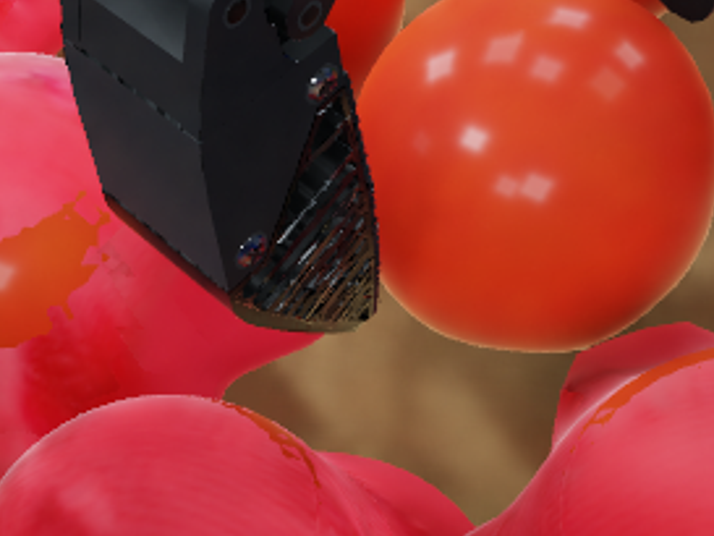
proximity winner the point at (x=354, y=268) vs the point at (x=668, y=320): The point at (x=354, y=268)
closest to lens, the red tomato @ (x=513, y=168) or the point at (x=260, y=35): The point at (x=260, y=35)
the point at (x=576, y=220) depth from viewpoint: 11.5 inches
